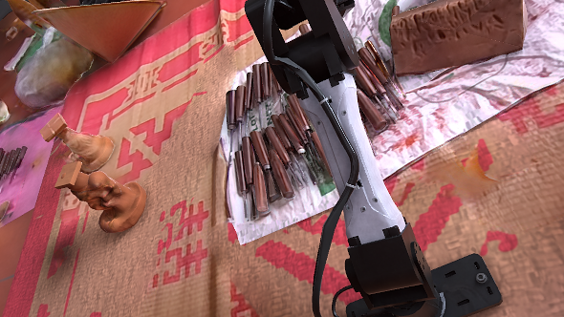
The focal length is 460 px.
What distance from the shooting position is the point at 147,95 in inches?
51.97

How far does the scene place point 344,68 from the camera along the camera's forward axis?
527 mm

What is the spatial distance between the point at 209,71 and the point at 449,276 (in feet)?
2.68

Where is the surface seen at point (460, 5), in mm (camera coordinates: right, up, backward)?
(288, 248, -752)

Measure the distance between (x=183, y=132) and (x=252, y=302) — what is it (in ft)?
1.69

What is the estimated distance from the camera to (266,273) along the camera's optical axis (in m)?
0.77

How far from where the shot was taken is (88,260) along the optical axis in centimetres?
106.2

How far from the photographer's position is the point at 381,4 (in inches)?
37.52

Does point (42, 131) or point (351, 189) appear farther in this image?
point (42, 131)

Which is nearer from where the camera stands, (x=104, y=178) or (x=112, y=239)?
(x=104, y=178)

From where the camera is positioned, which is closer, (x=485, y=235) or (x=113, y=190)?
(x=485, y=235)

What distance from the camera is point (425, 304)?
1.809 ft

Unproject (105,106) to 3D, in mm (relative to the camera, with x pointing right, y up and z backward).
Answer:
(-554, 163, -1418)

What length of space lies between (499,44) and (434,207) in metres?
0.28

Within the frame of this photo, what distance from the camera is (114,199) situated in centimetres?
101.2

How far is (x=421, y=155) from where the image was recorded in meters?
0.72

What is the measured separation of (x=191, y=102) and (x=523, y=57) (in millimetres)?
756

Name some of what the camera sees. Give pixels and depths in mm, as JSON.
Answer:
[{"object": "brown block", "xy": [498, 18], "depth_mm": 727}, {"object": "chisel", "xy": [262, 195], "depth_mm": 844}, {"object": "orange-brown figurine", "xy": [117, 219], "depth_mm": 1021}]
